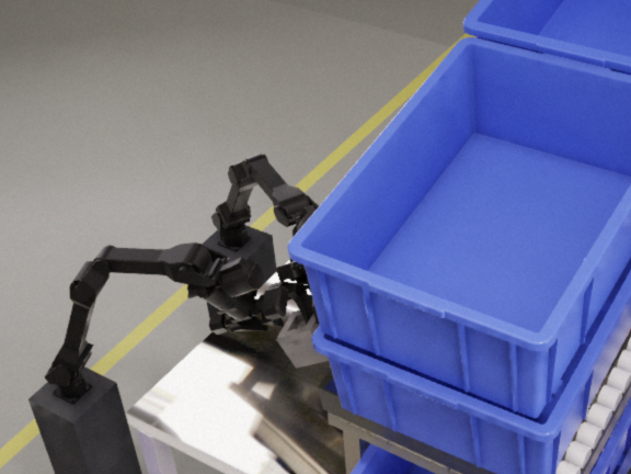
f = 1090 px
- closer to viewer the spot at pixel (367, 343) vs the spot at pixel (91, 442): The spot at pixel (367, 343)
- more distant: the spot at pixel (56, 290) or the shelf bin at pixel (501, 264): The spot at pixel (56, 290)
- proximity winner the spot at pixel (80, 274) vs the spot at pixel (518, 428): The spot at pixel (518, 428)
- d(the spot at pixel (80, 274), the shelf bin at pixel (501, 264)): 1.0m
